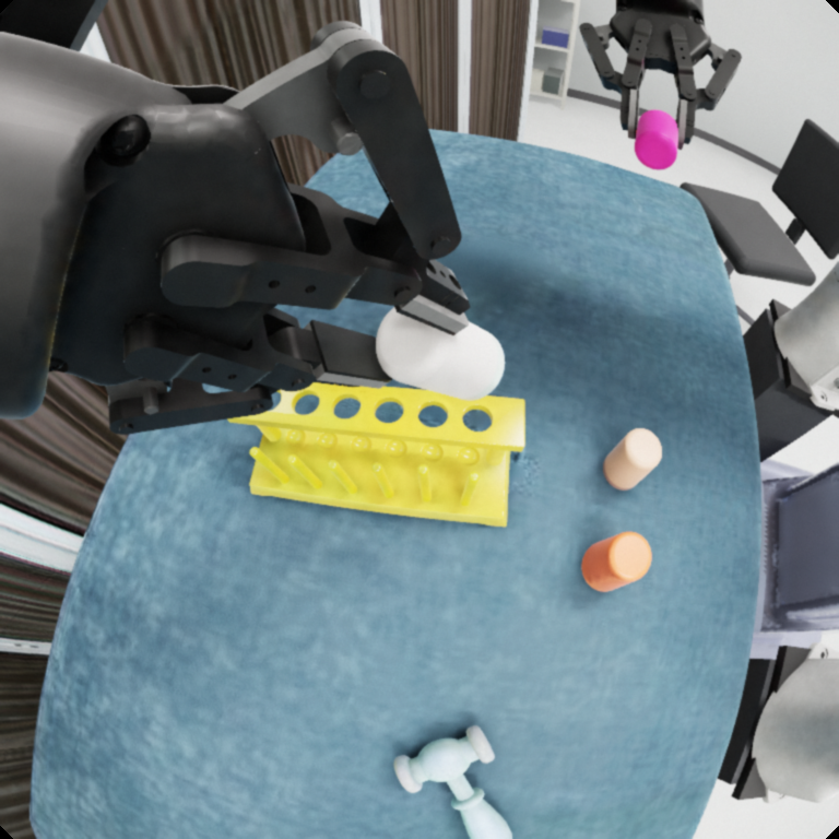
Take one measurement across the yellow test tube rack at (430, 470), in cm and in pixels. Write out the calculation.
True size: about 22.6 cm
Edge pixels: (262, 437), (510, 462)
Size in pixels = sqrt((510 - 262)^2 + (462 - 437)^2) = 249 px
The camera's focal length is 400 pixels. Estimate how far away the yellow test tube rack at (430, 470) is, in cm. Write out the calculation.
Distance from the camera = focal length * true size / size in pixels = 400 * 22.6 / 249 = 36.3 cm
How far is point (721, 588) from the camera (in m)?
0.287
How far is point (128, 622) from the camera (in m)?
0.294
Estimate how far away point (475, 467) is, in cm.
34.2
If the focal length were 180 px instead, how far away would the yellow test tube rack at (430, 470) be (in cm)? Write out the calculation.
Distance from the camera = focal length * true size / size in pixels = 180 * 22.6 / 249 = 16.3 cm
